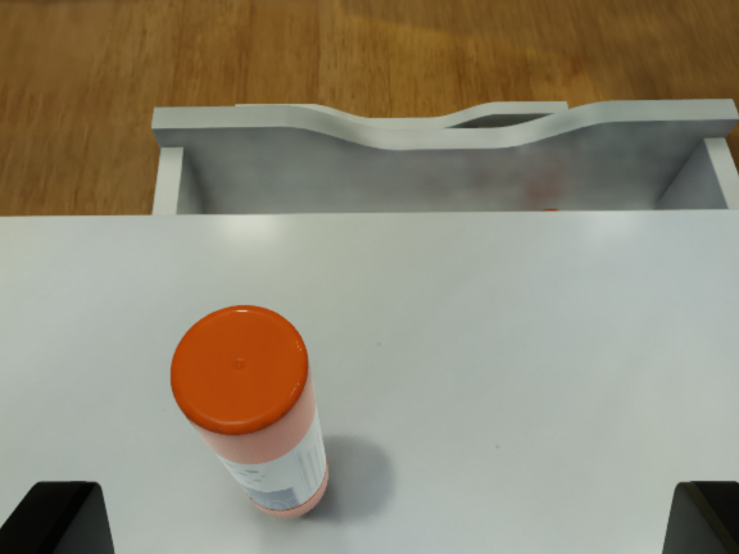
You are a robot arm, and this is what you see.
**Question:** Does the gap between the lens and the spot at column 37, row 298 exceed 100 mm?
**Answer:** yes

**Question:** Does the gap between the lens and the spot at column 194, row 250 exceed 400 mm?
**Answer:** no

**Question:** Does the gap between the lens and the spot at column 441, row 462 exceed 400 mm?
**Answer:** no

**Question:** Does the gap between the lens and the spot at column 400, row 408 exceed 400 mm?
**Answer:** no

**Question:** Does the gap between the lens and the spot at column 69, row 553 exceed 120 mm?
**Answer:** no

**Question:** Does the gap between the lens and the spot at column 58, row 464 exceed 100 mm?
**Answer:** yes

